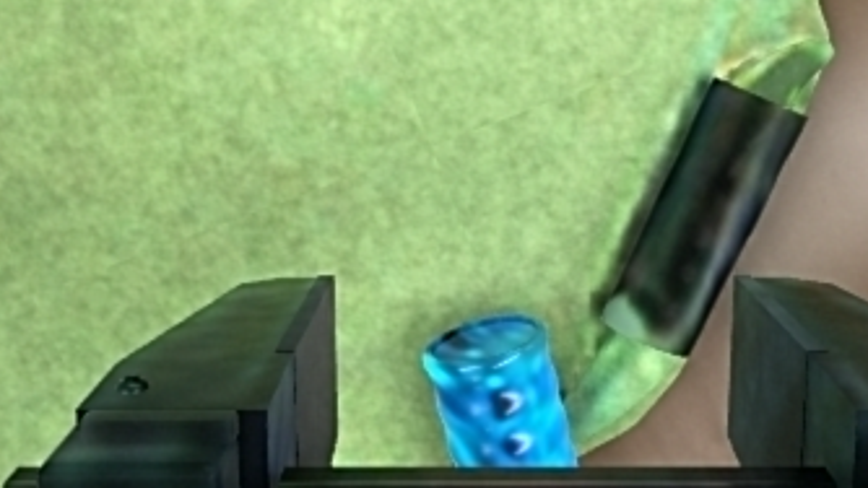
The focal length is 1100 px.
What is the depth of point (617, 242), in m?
0.202
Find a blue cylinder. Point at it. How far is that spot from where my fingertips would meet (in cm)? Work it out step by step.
Where the fingertips would meet: pixel (532, 352), depth ≈ 14.1 cm
Blue cylinder: pixel (518, 380), depth ≈ 18.4 cm
Ahead = object depth - fingertip depth = 18.4 - 14.1 = 4.3 cm
Right of the fingertips ≈ 0.0 cm
Down from the fingertips ≈ 1.2 cm
Distance = sqrt(ahead^2 + right^2 + down^2) = sqrt(4.3^2 + 0.0^2 + 1.2^2) = 4.5 cm
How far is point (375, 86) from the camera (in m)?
0.196
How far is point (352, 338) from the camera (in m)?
0.205
